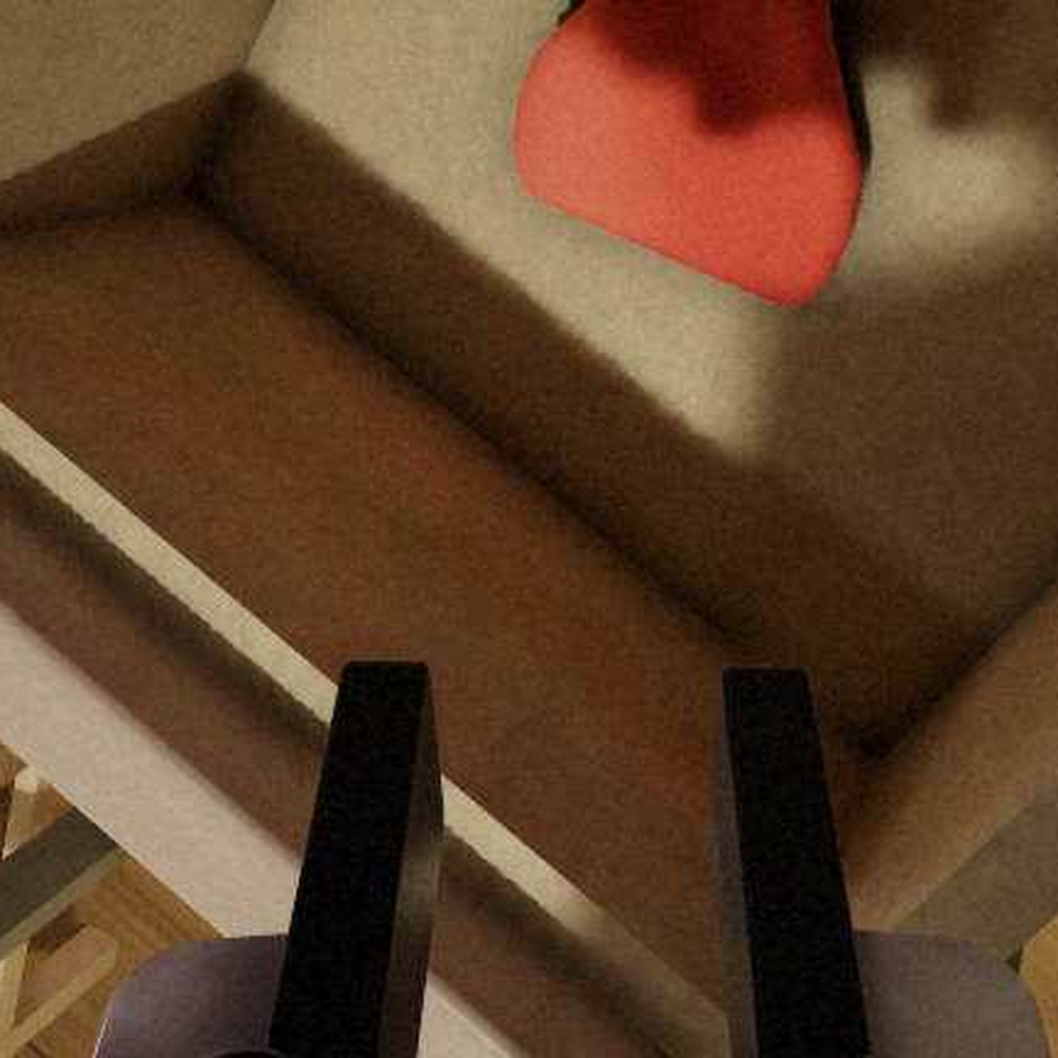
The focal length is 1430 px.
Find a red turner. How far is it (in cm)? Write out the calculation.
Pixel: (679, 177)
Edges: (514, 154), (859, 154)
Span in pixels = 859 - 514 = 345 px
Actual span ≈ 5.4 cm
Distance from the camera = focal length * actual span / span in pixels = 1430 * 5.4 / 345 = 22.4 cm
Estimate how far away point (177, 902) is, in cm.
139.7
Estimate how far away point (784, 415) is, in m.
0.229
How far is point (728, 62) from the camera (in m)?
0.200
